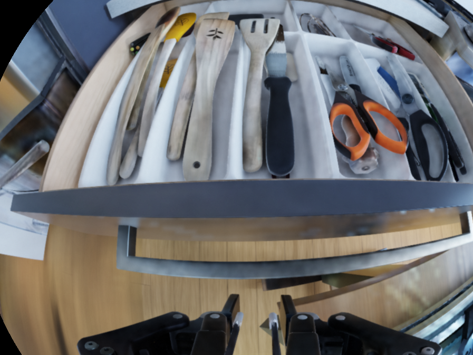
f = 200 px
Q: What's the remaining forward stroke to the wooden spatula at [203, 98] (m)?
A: 0.058m along the approach axis.
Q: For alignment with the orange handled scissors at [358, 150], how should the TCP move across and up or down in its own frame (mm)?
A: Go 93mm to the right and 129mm up.
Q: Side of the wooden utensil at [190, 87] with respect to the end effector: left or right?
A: Left for the wooden utensil at [190, 87].
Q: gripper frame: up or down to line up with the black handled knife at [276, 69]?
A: Go up.
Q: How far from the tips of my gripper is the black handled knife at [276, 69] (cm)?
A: About 26.5cm from the black handled knife at [276, 69].
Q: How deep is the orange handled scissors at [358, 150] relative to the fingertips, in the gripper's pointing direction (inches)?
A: Roughly 1.1in.
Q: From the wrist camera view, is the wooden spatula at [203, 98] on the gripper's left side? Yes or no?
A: yes
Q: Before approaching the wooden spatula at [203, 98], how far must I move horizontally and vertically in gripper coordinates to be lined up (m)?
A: Go 0.071m to the left and 0.209m up.
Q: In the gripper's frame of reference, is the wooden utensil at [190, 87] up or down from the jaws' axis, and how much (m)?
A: It's 0.231m up.
